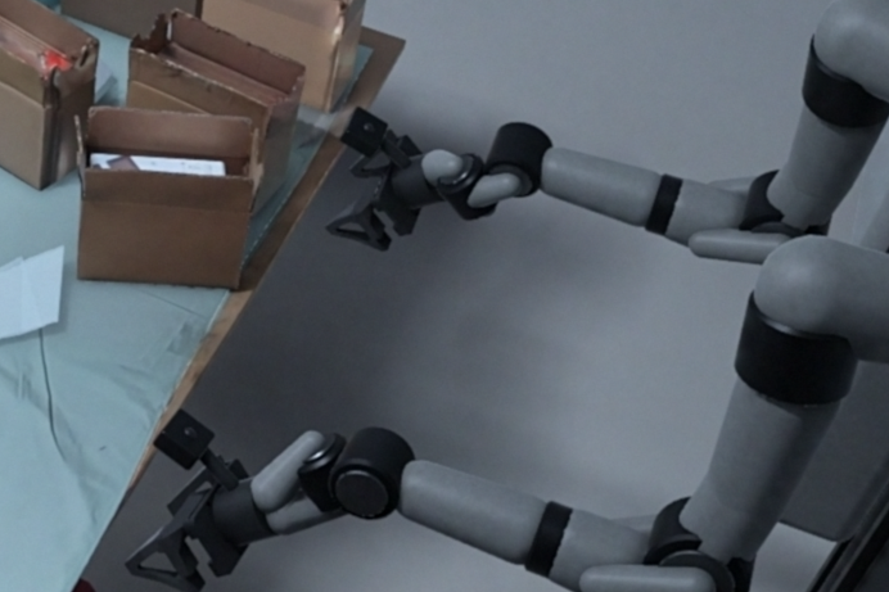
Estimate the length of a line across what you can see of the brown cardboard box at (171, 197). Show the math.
Real size ≈ 21.3 cm
Endpoints: (81, 192), (255, 203)
Size in pixels = √((255 − 81)² + (203 − 192)²) = 174 px
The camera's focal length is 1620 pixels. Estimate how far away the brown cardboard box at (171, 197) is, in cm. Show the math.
Distance = focal length × real size / size in pixels = 1620 × 21.3 / 174 = 198.3 cm
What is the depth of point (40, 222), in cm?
213.9
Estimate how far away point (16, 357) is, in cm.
197.2
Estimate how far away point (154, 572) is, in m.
1.478
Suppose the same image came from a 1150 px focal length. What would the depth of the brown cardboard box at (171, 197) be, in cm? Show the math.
Distance = focal length × real size / size in pixels = 1150 × 21.3 / 174 = 140.8 cm
